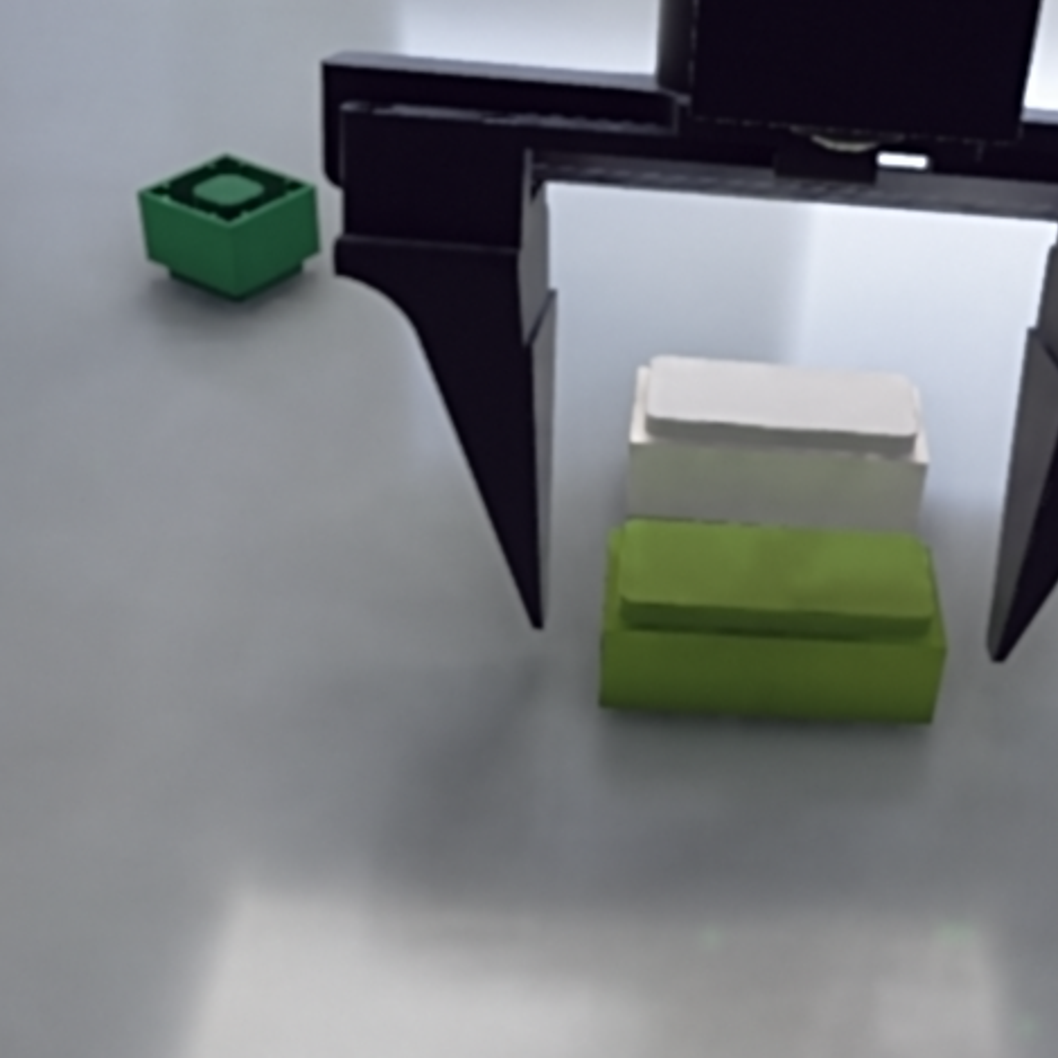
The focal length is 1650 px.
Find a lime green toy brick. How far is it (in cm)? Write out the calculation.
Location: (684, 639)
Endpoints: (602, 612), (944, 629)
Size in the image = √((944 - 602)² + (629 - 612)²) = 342 px
Actual size ≈ 6.3 cm
Distance = focal length · actual size / size in the image = 1650 · 6.3 / 342 = 30.4 cm
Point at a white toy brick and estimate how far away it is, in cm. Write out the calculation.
Location: (777, 422)
Endpoints: (631, 434), (926, 456)
Size in the image = √((926 - 631)² + (456 - 434)²) = 296 px
Actual size ≈ 6.3 cm
Distance = focal length · actual size / size in the image = 1650 · 6.3 / 296 = 35.1 cm
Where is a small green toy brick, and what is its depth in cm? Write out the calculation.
Location: (206, 228)
Endpoints: (153, 262), (317, 192)
Size in the image = √((317 - 153)² + (262 - 192)²) = 178 px
Actual size ≈ 4.6 cm
Distance = focal length · actual size / size in the image = 1650 · 4.6 / 178 = 42.6 cm
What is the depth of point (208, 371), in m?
0.397
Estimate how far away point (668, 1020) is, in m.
0.256
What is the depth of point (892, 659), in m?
0.304
